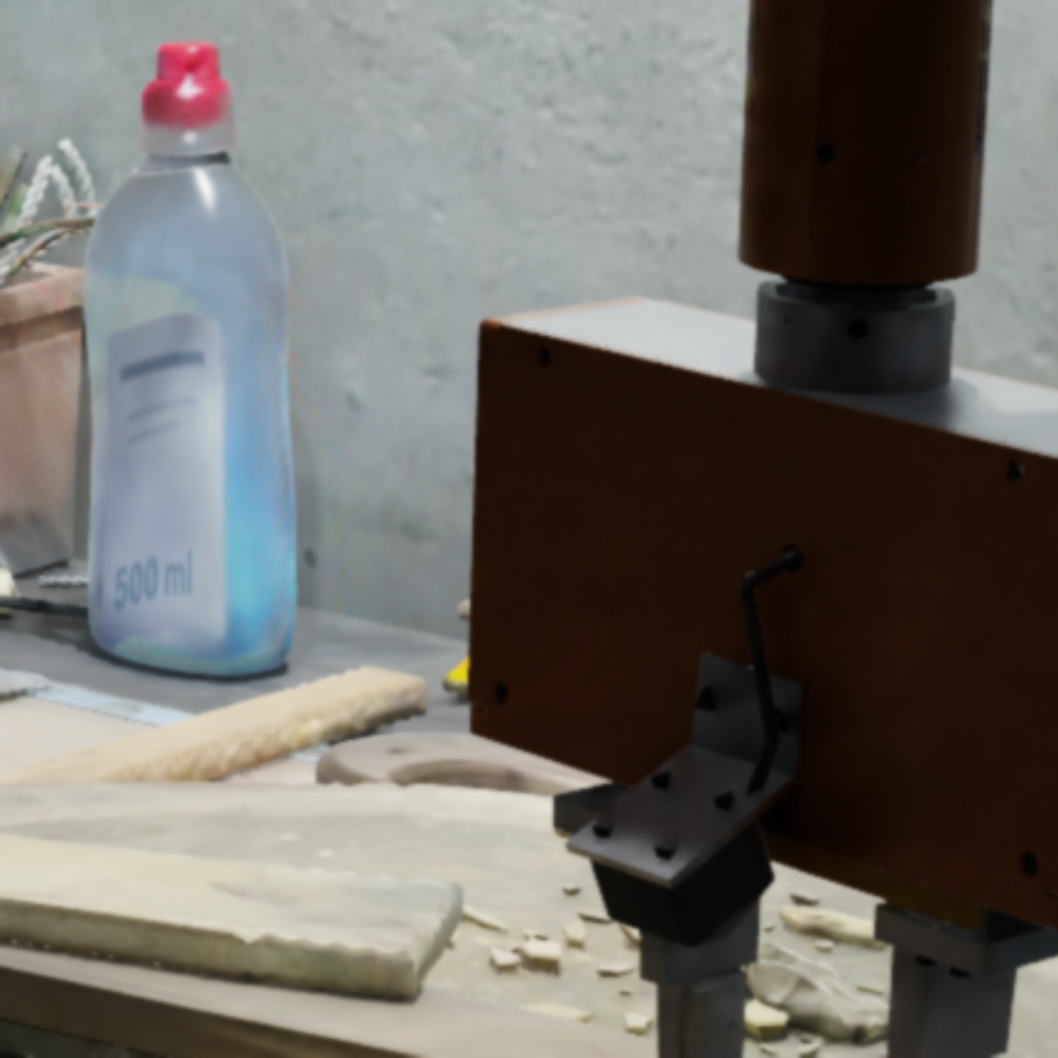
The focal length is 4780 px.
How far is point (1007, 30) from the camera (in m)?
1.61
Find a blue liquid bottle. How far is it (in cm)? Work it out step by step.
Location: (221, 407)
Endpoints: (185, 157), (194, 673)
Size in the image = √((194 - 185)² + (673 - 157)²) = 516 px
Real size ≈ 18.6 cm
Depth = focal length × real size / size in the image = 4780 × 18.6 / 516 = 172.3 cm
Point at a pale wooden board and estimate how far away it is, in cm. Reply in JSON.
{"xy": [297, 926], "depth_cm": 118.6}
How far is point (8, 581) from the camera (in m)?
1.80
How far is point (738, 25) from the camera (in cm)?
167.5
